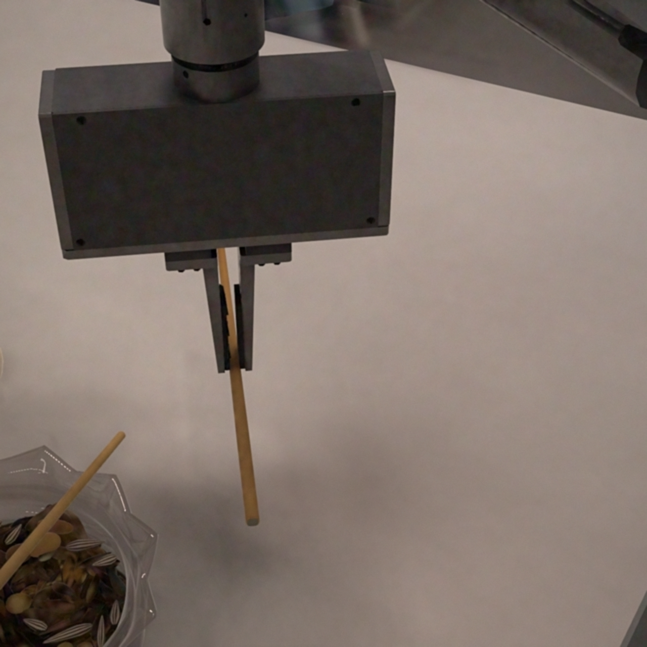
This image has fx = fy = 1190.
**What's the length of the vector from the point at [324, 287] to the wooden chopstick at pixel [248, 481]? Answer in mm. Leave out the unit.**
263

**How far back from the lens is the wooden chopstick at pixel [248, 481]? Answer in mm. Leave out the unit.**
604

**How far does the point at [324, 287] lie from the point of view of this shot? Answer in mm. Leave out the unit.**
842

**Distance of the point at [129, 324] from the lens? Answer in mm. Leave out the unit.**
818

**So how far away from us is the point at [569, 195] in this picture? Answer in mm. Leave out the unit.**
920

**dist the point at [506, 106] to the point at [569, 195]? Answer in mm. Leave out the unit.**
141

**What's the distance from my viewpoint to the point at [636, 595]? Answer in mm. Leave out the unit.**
633

